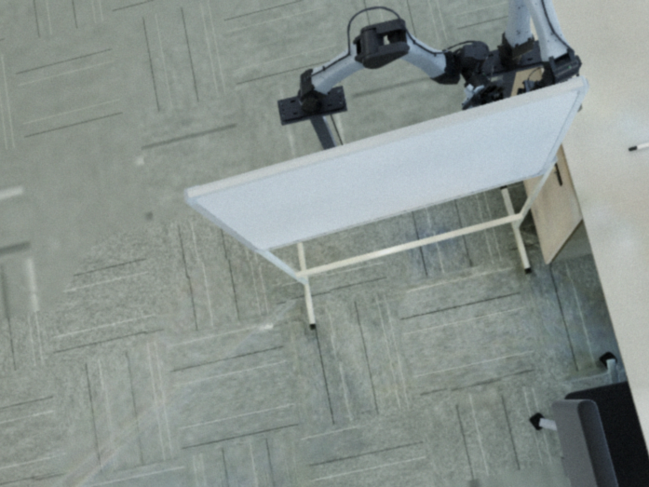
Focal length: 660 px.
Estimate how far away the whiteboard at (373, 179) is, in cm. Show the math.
True size ≈ 90.5 cm
Edge pixels: (216, 224), (571, 123)
Size in the image = sqrt((571 - 216)^2 + (224 - 123)^2) = 369 px
Depth = focal length * true size / size in the image = 660 * 90.5 / 369 = 161.9 cm
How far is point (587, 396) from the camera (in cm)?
213.3
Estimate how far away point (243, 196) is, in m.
1.518
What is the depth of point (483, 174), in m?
1.826
